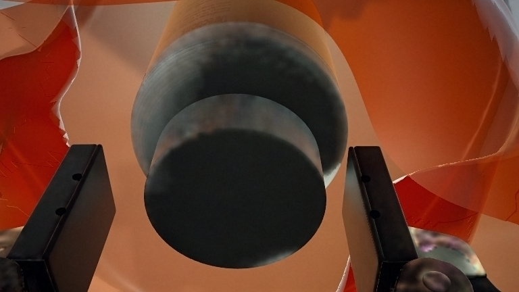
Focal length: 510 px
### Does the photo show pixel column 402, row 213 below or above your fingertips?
below

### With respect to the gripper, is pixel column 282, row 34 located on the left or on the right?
right

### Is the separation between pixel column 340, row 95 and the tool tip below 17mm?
nope

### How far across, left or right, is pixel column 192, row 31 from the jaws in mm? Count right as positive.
-8

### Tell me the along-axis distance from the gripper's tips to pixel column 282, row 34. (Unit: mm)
13

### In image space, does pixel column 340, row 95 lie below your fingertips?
nope

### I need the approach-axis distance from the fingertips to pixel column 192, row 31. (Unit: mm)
16

